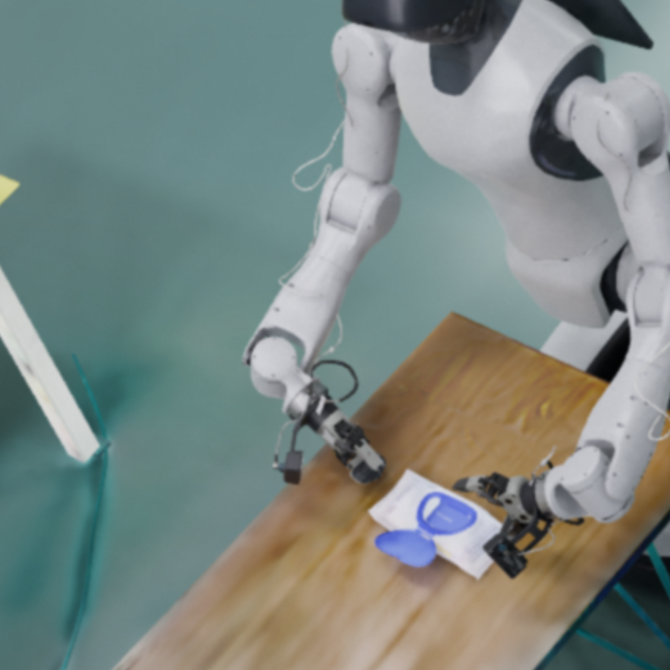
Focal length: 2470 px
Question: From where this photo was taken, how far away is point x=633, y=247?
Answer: around 12.2 ft

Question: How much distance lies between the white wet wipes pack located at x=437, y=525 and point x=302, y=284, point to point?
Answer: around 1.5 ft

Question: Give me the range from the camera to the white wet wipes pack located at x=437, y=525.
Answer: around 13.0 ft

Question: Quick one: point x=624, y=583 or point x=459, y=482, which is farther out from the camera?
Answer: point x=624, y=583

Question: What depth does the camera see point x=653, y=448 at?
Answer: around 12.0 ft

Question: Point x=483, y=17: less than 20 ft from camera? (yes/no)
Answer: yes

